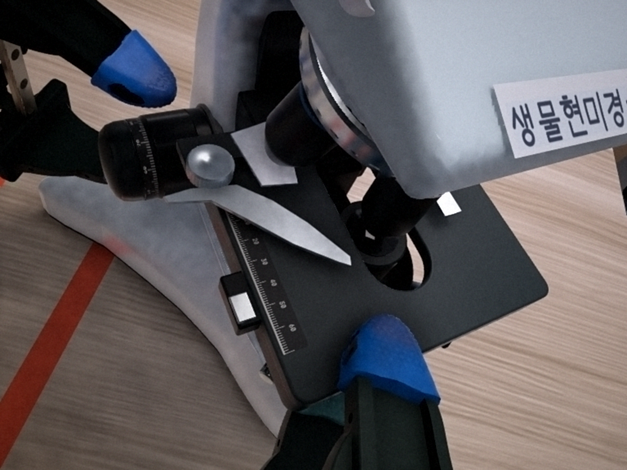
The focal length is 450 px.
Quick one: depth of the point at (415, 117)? ~0.086 m.
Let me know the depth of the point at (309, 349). ~0.156 m.
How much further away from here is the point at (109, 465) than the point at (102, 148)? ~0.060 m.
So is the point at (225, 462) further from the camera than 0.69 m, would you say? No.
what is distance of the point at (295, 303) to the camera ~0.163 m.
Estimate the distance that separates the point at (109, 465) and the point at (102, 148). ~0.192 m.
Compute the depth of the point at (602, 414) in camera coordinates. ~0.382 m.
